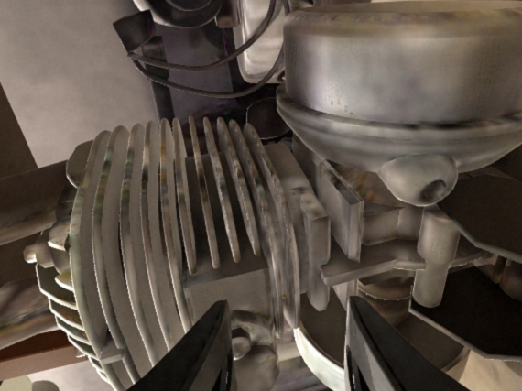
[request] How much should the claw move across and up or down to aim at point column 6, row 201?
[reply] 11.2 cm to the left, 0.9 cm up
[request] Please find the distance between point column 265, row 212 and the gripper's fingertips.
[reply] about 5.6 cm
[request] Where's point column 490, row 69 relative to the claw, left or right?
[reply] right
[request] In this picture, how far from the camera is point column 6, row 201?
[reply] about 14.0 cm
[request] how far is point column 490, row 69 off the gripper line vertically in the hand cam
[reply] 6.1 cm up
